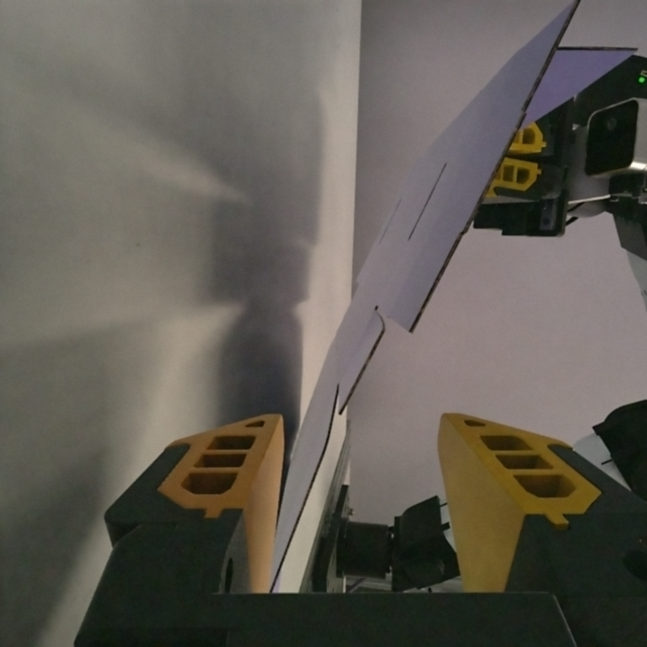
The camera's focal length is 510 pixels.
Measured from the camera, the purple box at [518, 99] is 14.2 cm away.
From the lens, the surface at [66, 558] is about 12.2 cm away.
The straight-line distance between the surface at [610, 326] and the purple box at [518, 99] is 81.5 cm.
